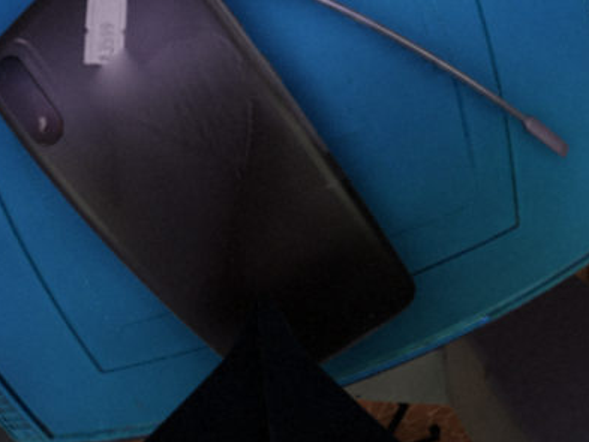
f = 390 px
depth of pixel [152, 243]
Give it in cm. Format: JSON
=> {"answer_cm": 11.5}
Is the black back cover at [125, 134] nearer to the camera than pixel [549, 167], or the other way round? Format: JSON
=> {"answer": "black back cover at [125, 134]"}
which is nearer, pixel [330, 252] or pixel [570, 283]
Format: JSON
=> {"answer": "pixel [330, 252]"}
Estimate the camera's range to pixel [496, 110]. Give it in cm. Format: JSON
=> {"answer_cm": 12.9}
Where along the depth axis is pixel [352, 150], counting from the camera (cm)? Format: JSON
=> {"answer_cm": 12.8}
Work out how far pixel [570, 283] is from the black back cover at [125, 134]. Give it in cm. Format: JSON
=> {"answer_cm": 45.8}
